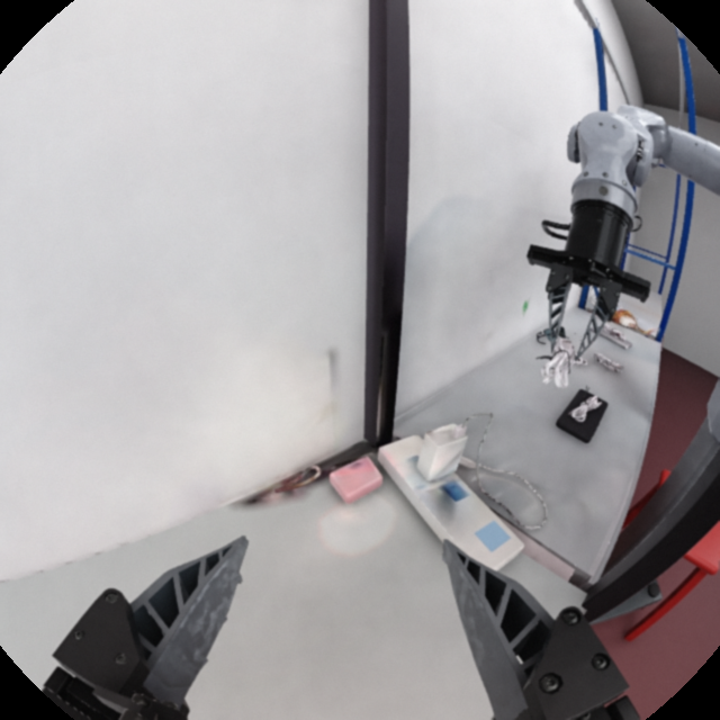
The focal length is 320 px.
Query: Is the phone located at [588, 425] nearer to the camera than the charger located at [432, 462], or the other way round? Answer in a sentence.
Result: Between the charger located at [432, 462] and the phone located at [588, 425], the lens is nearest to the charger.
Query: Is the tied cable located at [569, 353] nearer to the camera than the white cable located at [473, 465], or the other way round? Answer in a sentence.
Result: Between the white cable located at [473, 465] and the tied cable located at [569, 353], the lens is nearest to the tied cable.
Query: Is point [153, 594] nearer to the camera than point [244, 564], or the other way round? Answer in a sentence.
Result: Between point [244, 564] and point [153, 594], the lens is nearest to point [153, 594].
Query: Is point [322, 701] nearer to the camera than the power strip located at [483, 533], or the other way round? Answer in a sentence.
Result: Between the power strip located at [483, 533] and point [322, 701], the lens is nearest to point [322, 701].
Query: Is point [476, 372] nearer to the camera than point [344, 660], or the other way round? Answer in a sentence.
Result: Between point [344, 660] and point [476, 372], the lens is nearest to point [344, 660].
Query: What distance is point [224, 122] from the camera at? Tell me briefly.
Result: The z-distance from the camera to point [224, 122] is 19.1 cm.
